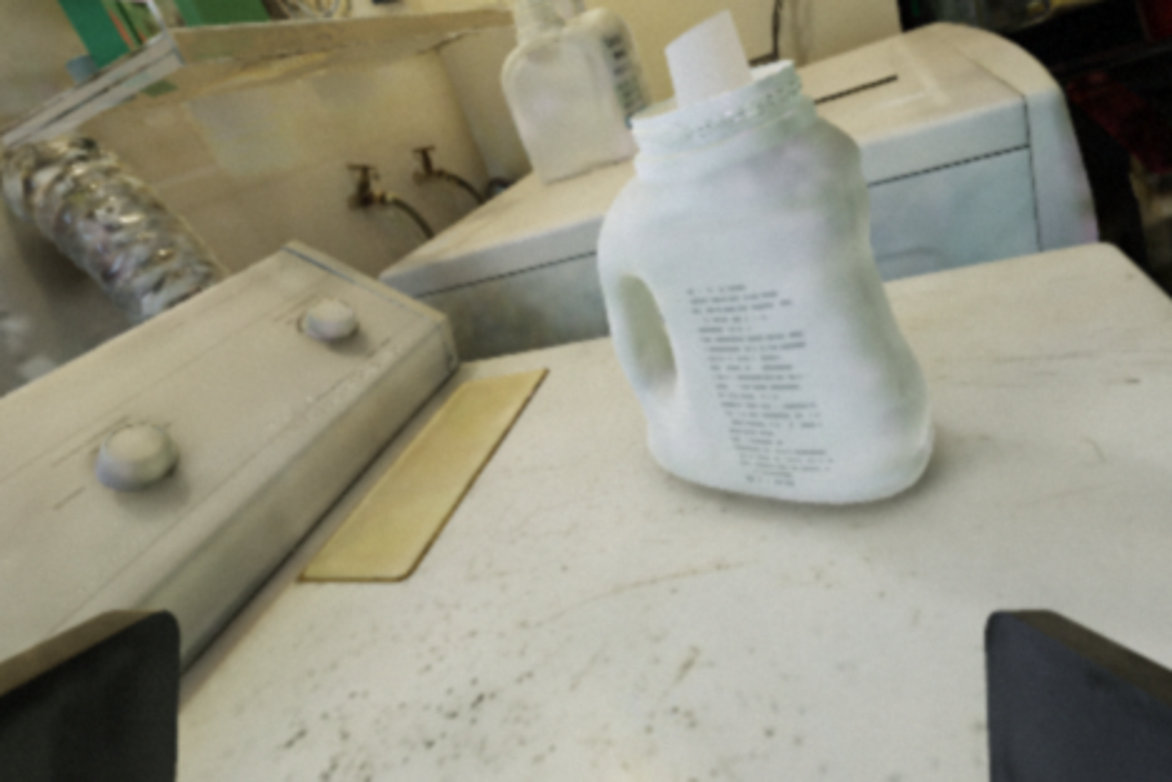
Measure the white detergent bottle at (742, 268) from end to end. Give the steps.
Physical size ≈ 20.6 cm
Endpoints: (676, 40), (810, 501)
Size in the image = √((810 − 676)² + (501 − 40)²) = 480 px
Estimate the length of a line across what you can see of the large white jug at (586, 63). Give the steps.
Physical size ≈ 20.3 cm
Endpoints: (502, 90), (636, 48)
Size in the image = √((636 − 502)² + (90 − 48)²) = 140 px
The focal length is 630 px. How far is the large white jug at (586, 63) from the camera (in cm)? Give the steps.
Depth = focal length × physical size ÷ size in the image = 630 × 20.3 ÷ 140 = 91.3 cm
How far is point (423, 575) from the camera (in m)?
0.358
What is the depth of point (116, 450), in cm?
37.0
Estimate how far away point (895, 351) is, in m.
0.266
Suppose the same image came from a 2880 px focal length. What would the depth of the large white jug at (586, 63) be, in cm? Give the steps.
Depth = focal length × physical size ÷ size in the image = 2880 × 20.3 ÷ 140 = 417.6 cm
